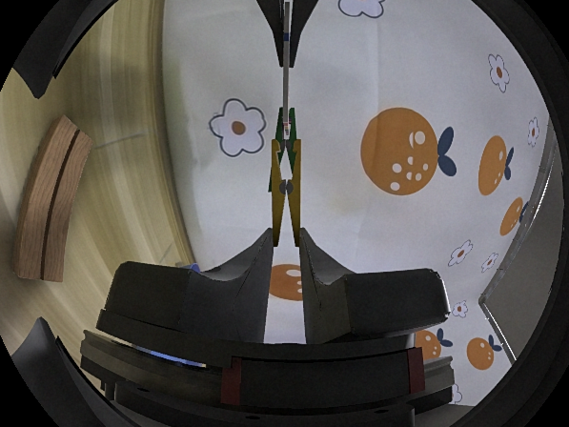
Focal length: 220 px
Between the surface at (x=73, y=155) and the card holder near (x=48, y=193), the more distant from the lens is the surface at (x=73, y=155).
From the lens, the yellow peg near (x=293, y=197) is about 0.138 meters away.
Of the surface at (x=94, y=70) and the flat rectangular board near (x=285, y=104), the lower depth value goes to the flat rectangular board near (x=285, y=104).
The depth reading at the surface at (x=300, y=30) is 0.101 meters.
